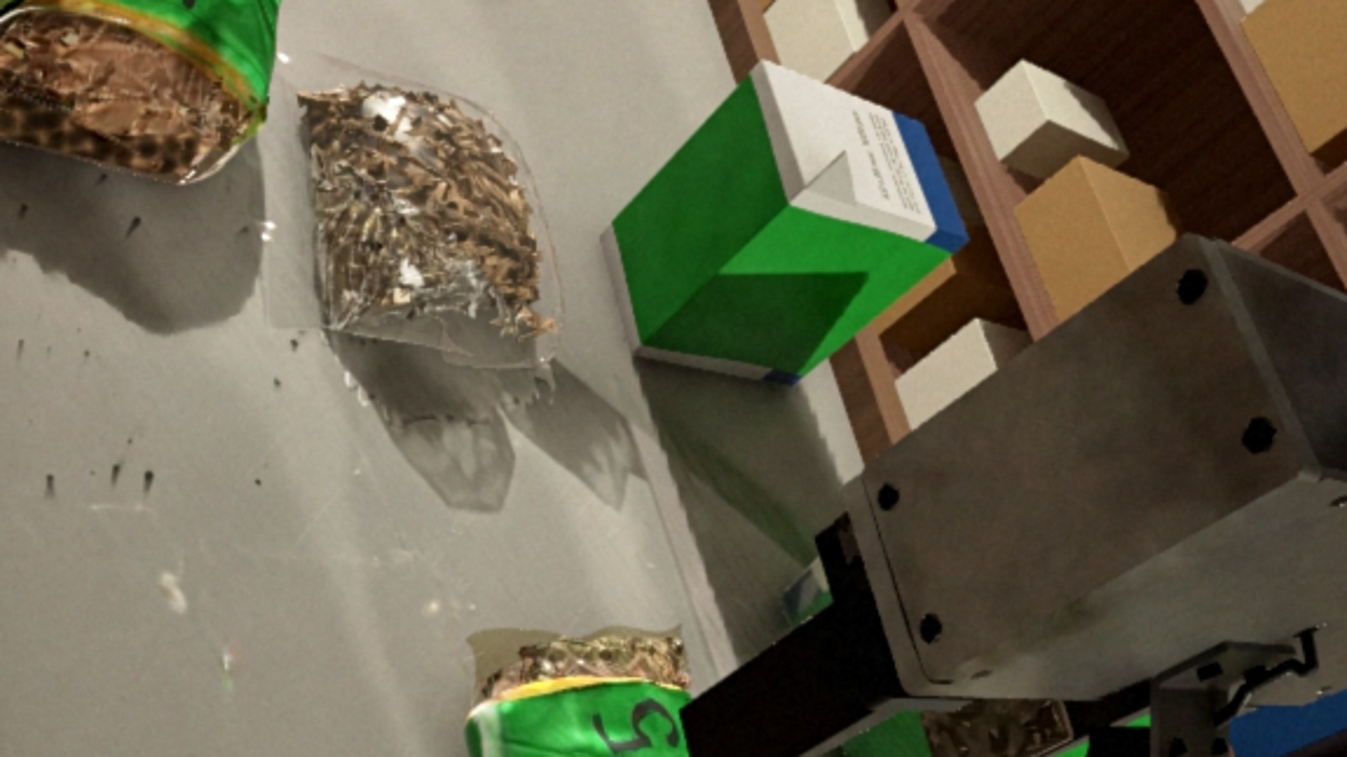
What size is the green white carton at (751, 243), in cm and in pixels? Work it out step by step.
Real size ~ 14.7 cm
Edge pixels: (627, 346), (905, 117)
Size in the image = sqrt((905 - 627)**2 + (346 - 117)**2) = 360 px
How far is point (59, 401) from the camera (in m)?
0.413
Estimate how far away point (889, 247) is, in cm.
56.3
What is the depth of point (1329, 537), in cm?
23.4
